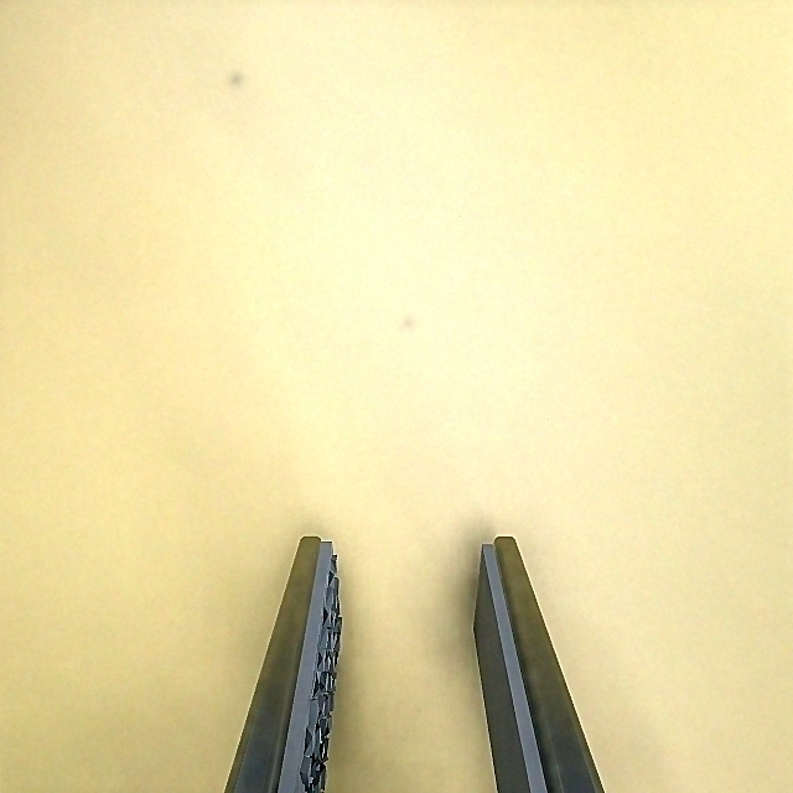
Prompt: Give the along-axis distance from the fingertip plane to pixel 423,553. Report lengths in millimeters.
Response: 8 mm.

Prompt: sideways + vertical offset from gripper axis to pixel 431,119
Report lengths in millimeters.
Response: Right 5 mm / up 83 mm.

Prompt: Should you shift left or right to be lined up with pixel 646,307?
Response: Right.

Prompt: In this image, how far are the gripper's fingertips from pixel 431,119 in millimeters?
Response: 98 mm.

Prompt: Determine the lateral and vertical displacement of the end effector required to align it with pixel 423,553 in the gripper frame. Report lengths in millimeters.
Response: Right 4 mm / up 1 mm.

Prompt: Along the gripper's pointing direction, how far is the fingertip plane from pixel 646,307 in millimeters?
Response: 33 mm.

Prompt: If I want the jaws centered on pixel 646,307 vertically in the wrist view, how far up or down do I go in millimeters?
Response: Up 47 mm.

